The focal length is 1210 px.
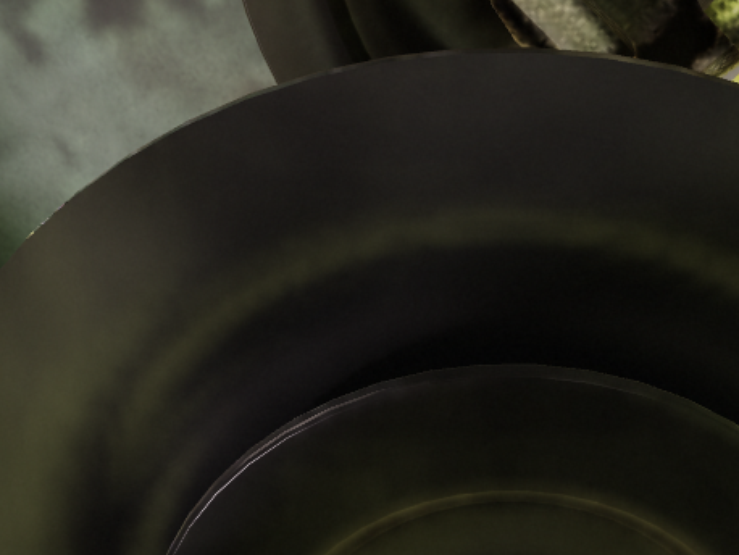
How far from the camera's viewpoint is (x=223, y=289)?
100 mm

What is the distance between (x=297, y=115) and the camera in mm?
92

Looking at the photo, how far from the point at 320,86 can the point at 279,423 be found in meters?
0.032

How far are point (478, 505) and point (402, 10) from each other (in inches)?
3.76

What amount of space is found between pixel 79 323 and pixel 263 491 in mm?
20

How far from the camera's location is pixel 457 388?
9.4 centimetres

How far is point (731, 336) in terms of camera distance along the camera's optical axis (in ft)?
0.324

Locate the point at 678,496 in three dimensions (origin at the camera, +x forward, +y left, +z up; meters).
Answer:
(0.095, -0.025, -0.018)

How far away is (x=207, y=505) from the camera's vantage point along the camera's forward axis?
101 mm

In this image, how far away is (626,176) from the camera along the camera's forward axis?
91 mm

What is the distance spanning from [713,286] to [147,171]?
0.149 ft

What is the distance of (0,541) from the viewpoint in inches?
4.45

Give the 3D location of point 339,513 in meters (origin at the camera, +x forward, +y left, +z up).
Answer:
(0.099, 0.002, -0.019)

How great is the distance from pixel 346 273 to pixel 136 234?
0.65 inches

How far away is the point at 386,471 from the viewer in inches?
3.82

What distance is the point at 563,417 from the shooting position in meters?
0.093

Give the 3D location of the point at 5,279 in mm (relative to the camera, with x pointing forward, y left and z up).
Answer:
(101, 29, 0)
